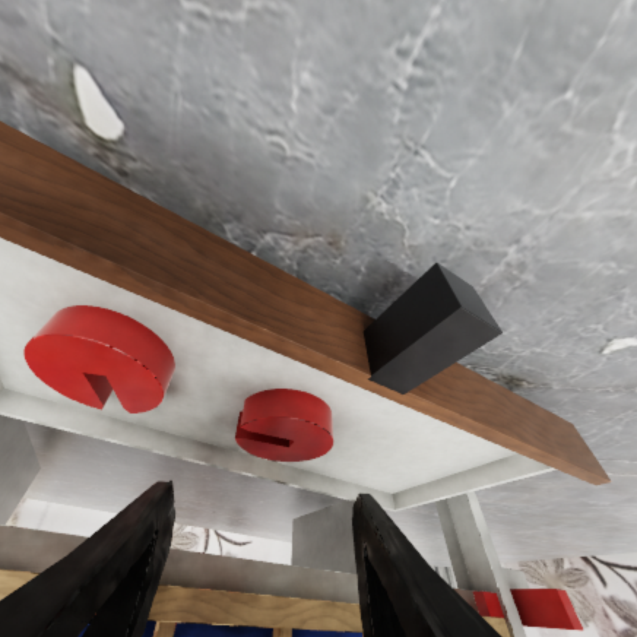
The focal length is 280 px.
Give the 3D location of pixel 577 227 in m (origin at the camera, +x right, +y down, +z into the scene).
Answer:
(0.071, -0.022, 0.097)

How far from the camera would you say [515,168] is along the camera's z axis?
86mm

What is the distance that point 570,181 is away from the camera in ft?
0.293

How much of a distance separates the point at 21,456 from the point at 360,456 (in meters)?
0.228

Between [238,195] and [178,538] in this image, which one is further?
[178,538]

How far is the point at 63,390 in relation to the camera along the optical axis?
0.291 feet

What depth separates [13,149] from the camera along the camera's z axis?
5.8 centimetres

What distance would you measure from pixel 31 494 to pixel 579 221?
0.524m

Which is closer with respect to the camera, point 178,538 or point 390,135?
point 390,135

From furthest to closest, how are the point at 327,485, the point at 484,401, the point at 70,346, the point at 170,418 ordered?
the point at 327,485 → the point at 170,418 → the point at 484,401 → the point at 70,346

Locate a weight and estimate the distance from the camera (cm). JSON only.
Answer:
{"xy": [304, 424], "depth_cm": 10.6}

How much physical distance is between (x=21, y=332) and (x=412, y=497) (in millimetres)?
231

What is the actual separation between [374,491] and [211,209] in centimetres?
20.4

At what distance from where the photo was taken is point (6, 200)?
4.8 cm

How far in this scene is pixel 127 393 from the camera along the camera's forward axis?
91mm

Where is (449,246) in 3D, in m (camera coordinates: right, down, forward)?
(0.038, -0.019, 0.098)

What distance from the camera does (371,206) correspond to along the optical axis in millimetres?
89

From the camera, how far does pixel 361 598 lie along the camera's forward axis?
7.2 centimetres
